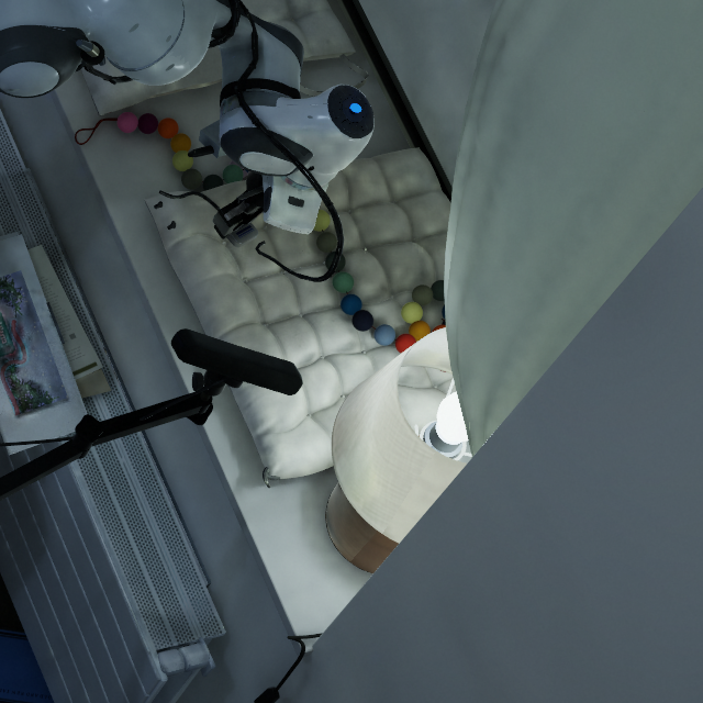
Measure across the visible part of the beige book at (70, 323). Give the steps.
True size ≈ 22.5 cm
Endpoints: (42, 246), (96, 394)
Size in the image = sqrt((96 - 42)^2 + (394 - 246)^2) = 158 px
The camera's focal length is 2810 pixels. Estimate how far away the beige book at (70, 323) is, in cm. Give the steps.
Depth = focal length * true size / size in the image = 2810 * 22.5 / 158 = 400.2 cm
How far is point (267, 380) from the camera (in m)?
3.24
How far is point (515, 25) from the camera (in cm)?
299.9
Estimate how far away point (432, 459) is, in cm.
333.7
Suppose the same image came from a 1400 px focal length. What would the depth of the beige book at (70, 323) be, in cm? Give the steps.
Depth = focal length * true size / size in the image = 1400 * 22.5 / 158 = 199.4 cm
